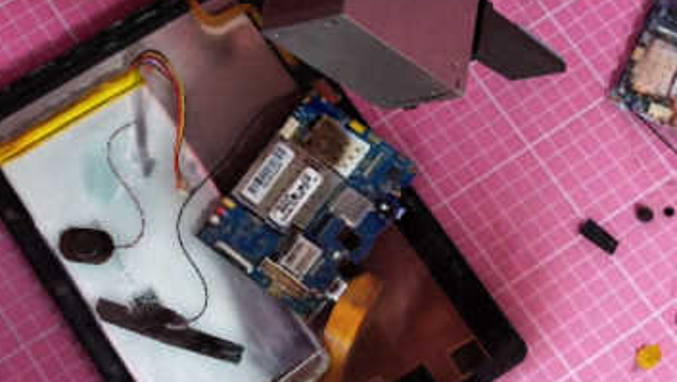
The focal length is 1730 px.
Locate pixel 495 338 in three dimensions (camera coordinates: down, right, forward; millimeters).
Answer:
(68, 72, 799)

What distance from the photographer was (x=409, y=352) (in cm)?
79.4

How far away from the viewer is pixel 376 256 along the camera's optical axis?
2.649 feet

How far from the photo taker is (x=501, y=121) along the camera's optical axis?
2.762ft

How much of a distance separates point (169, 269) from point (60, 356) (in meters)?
0.064

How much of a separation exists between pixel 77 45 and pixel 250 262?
136mm

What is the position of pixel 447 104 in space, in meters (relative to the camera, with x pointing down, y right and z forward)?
(-0.042, 0.053, 0.842)

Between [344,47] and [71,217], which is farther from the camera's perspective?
[71,217]

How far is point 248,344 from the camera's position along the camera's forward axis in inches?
30.82

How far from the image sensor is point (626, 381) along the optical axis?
31.74 inches

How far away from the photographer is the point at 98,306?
77.8cm

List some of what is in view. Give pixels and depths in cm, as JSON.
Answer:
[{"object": "small black speaker", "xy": [83, 240], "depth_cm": 78.5}, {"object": "tablet battery", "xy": [60, 200], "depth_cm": 79.6}, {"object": "black antenna strip", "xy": [158, 321], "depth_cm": 77.9}, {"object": "thin orange ribbon cable", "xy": [192, 2], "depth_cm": 83.6}]

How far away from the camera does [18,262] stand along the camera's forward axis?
0.794m

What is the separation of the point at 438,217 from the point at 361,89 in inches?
4.34

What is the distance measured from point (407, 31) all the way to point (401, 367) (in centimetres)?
17.0

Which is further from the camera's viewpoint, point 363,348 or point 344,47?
point 363,348

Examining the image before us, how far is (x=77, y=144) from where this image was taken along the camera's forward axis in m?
0.805

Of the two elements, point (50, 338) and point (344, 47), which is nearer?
point (344, 47)
